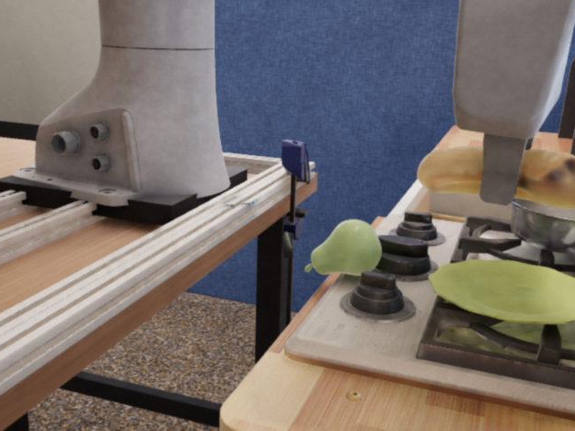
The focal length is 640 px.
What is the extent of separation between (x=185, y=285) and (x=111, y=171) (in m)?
0.159

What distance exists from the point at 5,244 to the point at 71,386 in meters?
0.615

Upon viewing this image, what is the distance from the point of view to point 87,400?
4.118 ft

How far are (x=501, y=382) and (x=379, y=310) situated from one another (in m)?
0.091

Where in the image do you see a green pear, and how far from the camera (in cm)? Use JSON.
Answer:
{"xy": [353, 235], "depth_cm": 45.2}

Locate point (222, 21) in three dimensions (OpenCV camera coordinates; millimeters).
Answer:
(-147, -439, 1457)

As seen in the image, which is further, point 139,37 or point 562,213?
point 139,37

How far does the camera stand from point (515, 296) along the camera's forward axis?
0.388 metres

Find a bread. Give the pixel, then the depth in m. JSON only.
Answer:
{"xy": [545, 169], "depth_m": 0.347}

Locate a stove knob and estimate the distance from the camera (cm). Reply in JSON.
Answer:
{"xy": [398, 262], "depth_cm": 47.1}

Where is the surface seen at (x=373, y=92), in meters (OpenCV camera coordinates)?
(0.184, -0.265, 1.380)

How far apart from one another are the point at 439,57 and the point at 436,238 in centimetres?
85.4

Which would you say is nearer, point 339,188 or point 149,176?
point 149,176

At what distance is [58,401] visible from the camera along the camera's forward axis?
1249mm

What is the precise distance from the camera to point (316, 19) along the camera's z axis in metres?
1.382

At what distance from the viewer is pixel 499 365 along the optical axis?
343mm

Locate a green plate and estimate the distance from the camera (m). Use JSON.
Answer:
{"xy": [466, 290], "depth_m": 0.393}

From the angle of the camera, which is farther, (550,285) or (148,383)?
(148,383)

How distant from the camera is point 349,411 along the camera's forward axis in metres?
0.329

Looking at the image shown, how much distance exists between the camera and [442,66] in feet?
4.323

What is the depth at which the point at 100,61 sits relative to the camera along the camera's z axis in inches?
24.44
